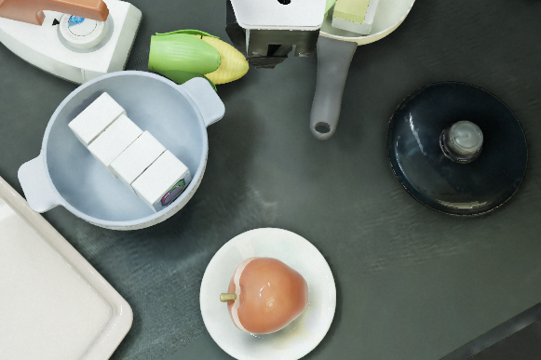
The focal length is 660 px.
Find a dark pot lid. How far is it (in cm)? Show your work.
Location: (458, 156)
Opposite edges: (405, 97), (508, 200)
Apparent size = sqrt((508 - 405)**2 + (200 - 97)**2) = 146 px
Actual size ~ 11.4 cm
Depth = focal length * actual size / apparent size = 660 * 11.4 / 146 = 51.5 cm
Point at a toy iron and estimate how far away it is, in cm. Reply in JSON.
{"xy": [67, 36], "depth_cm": 52.7}
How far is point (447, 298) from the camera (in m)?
0.50
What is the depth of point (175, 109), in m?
0.52
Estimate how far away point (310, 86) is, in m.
0.56
